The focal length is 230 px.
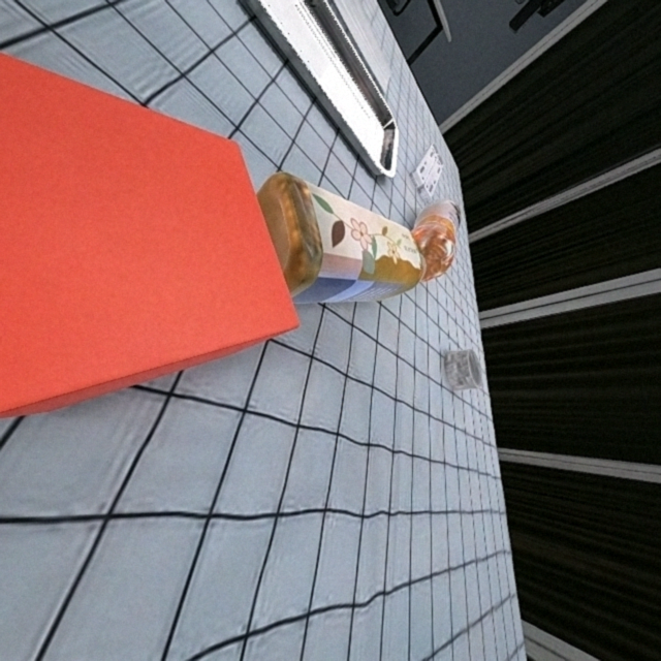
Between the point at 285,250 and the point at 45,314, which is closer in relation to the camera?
the point at 45,314

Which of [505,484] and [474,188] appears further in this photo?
[474,188]

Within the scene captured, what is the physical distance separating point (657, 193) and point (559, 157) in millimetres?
311

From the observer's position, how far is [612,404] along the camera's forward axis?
0.640m

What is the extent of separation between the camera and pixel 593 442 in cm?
69.2

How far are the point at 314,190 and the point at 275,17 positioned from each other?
9.34 inches

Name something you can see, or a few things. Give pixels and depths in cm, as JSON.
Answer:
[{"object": "white sheet", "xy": [383, 70], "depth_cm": 46.9}, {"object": "metallic tray", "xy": [322, 72], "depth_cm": 28.3}, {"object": "small round container", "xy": [455, 365], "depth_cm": 32.5}]

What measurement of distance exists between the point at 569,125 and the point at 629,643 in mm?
1344

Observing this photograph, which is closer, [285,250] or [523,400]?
[285,250]

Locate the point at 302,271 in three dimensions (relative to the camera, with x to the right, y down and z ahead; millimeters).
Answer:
(-14, -29, 109)

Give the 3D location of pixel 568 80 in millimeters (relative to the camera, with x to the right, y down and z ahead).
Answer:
(782, -823, 744)

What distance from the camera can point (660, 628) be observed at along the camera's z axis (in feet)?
1.287

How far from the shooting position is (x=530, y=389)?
2.475 feet

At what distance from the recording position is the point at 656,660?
366mm

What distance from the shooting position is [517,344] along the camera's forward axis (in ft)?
2.429

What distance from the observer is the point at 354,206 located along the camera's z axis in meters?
0.143

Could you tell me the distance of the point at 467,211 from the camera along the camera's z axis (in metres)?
1.046
